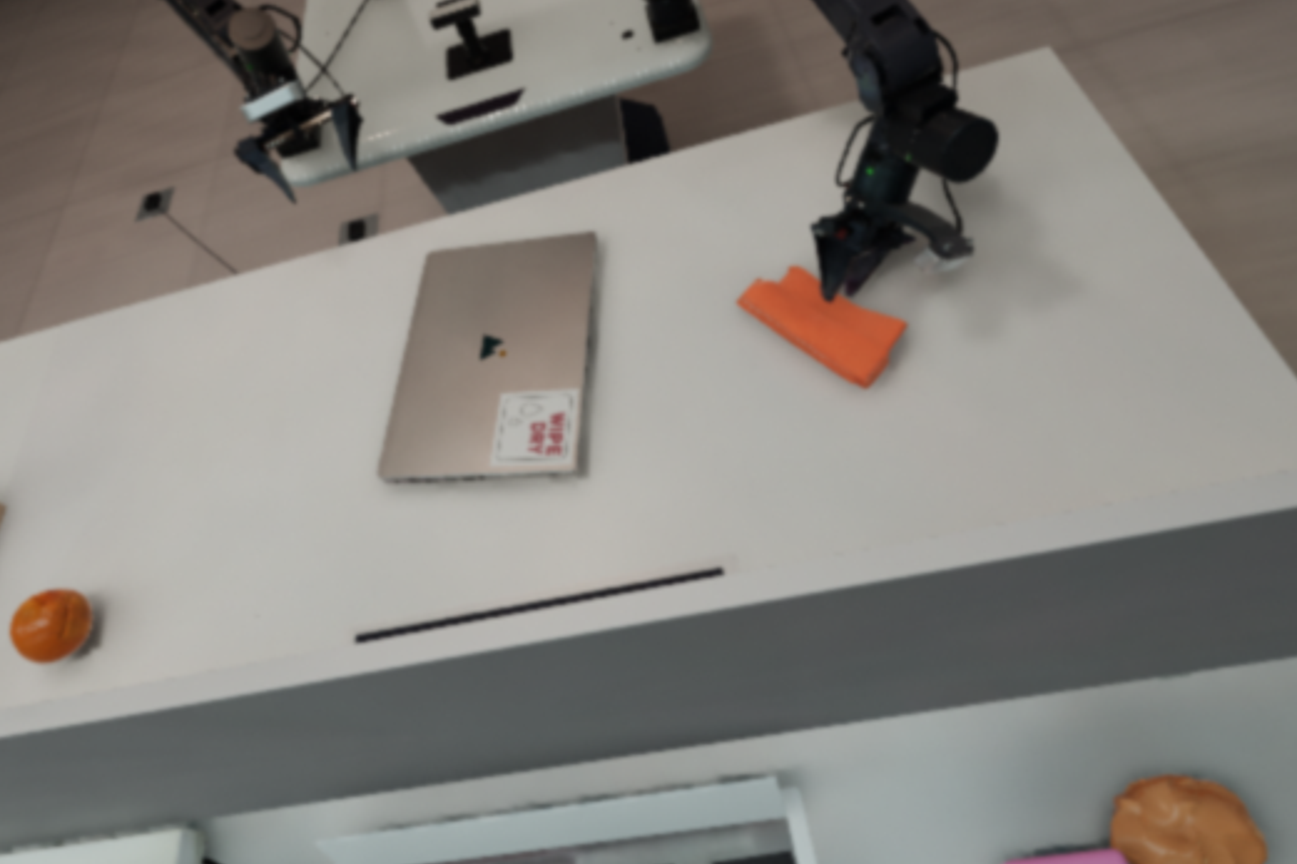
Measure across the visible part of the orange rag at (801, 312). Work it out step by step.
Actual span ≈ 15.4 cm
Opposite edges: (752, 286), (888, 358)
Span in pixels = √((888 - 752)² + (358 - 286)²) = 154 px
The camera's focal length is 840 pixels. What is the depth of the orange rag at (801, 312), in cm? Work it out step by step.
Depth = focal length · actual span / span in pixels = 840 · 15.4 / 154 = 84.0 cm
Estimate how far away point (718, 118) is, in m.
2.184
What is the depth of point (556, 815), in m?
0.645
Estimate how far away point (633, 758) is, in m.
0.704
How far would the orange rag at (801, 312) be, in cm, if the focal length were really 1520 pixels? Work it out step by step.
Depth = focal length · actual span / span in pixels = 1520 · 15.4 / 154 = 152.0 cm
